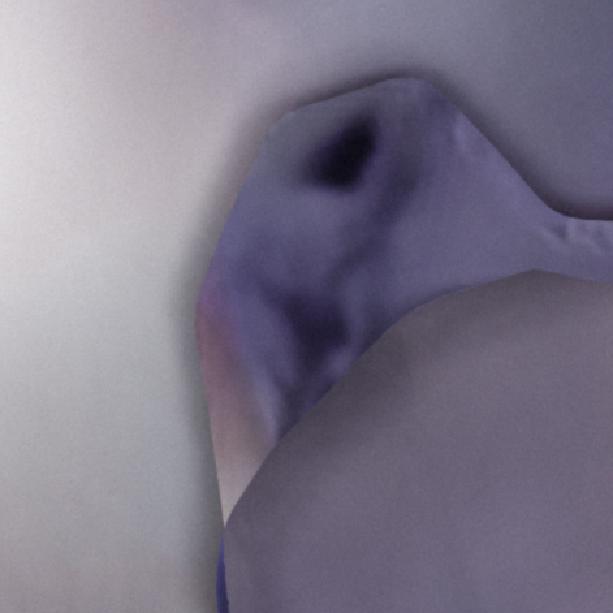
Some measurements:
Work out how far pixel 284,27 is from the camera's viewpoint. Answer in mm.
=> 157
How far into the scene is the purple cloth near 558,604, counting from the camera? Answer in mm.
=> 185
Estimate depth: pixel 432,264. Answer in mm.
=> 164
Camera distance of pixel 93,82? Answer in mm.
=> 163
